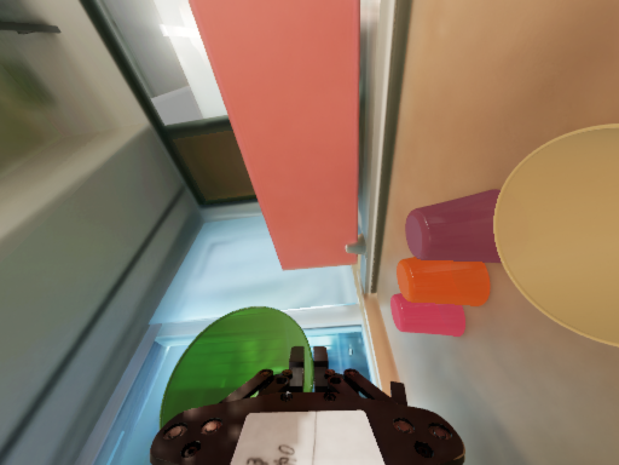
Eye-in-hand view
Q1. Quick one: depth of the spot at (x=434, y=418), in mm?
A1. 70 millimetres.

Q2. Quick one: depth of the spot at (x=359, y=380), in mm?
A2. 96 millimetres.

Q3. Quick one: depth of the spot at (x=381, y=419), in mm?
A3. 69 millimetres.

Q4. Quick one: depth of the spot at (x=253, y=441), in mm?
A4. 61 millimetres.

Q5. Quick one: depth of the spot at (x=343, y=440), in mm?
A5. 62 millimetres.

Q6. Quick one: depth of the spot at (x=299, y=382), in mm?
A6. 99 millimetres.

